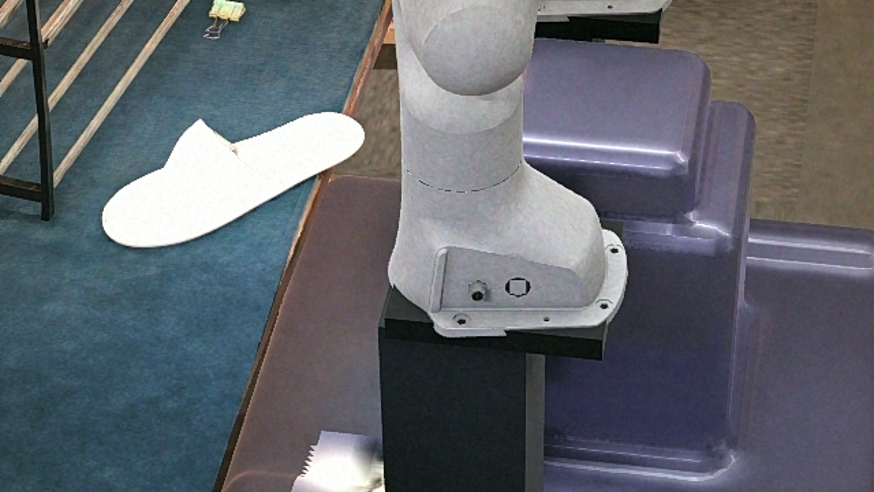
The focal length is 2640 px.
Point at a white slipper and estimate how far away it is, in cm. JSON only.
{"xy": [301, 149], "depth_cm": 265.7}
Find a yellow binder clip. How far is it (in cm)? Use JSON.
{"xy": [231, 11], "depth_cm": 284.0}
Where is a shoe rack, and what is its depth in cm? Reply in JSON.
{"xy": [8, 187], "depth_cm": 257.6}
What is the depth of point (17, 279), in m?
2.521
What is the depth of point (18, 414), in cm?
237.8
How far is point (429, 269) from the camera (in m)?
2.410
